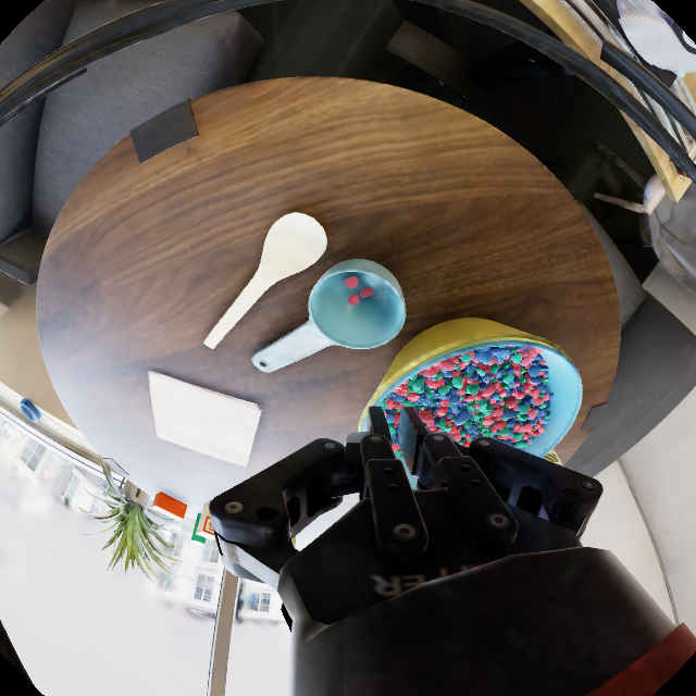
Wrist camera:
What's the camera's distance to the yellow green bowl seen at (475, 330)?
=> 185 millimeters
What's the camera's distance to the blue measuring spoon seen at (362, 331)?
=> 226 millimeters
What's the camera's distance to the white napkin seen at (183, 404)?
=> 301 millimeters
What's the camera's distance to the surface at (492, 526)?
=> 64 millimeters
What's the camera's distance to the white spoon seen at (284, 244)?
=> 201 millimeters
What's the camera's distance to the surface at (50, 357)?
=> 272 millimeters
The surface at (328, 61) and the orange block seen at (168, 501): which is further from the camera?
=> the surface at (328, 61)
